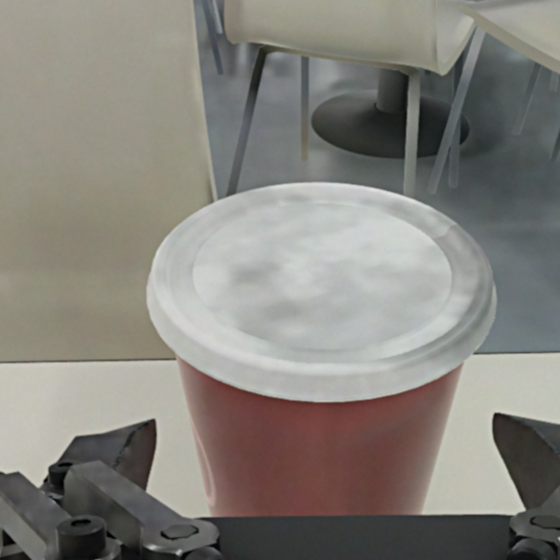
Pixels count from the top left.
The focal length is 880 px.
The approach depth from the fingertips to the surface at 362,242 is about 0.4 in.
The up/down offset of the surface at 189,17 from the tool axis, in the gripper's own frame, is 6.4 in up.
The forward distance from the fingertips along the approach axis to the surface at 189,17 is 15.7 in.
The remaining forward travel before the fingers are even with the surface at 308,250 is 0.3 in.
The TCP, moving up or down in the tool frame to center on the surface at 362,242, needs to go 1.8 in up.
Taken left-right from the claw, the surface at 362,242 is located 0.4 in right.
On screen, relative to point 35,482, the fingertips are higher.
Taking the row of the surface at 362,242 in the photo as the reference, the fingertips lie below it.
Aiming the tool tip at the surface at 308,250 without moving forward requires 0.2 in left and 1.8 in up.
